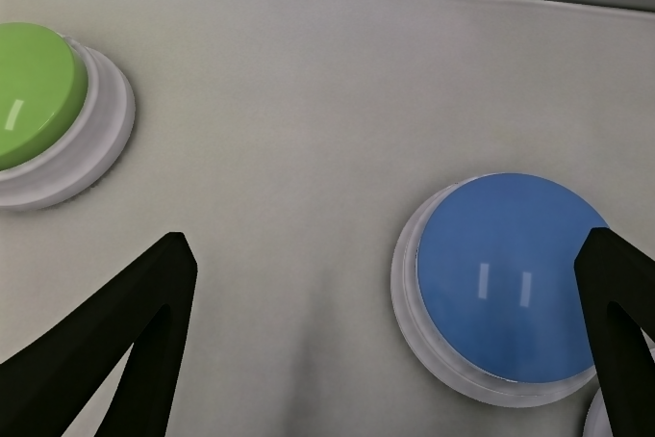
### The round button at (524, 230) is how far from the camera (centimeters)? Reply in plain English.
The round button at (524, 230) is at a depth of 14.4 cm.

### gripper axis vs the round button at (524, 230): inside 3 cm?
No

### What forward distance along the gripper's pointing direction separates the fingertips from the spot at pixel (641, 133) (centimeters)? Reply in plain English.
In the pointing direction, the distance still to close between the jaws and the spot at pixel (641, 133) is 10.1 cm.

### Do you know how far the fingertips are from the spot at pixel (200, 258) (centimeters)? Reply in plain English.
The separation between the fingertips and the spot at pixel (200, 258) measures 11.8 cm.

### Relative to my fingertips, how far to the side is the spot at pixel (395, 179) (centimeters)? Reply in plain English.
To line the gripper up with the spot at pixel (395, 179), it needs to move 0.9 cm right.

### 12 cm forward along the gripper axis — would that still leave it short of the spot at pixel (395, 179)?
No

